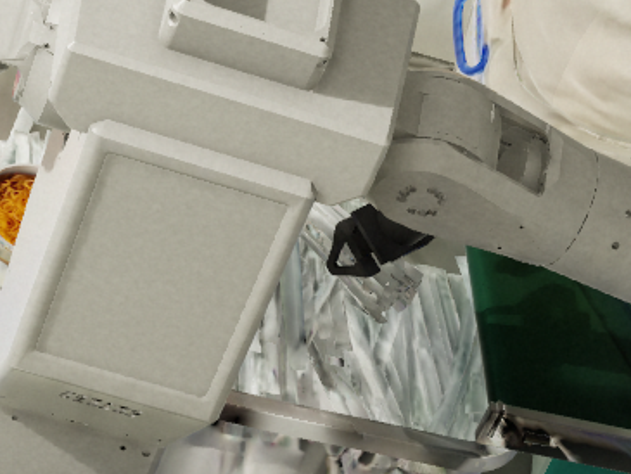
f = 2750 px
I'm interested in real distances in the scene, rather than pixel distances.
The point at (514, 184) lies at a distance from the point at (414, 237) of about 0.55 metres.
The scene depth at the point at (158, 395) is 2.29 metres.
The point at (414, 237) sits 2.92 metres from the camera.
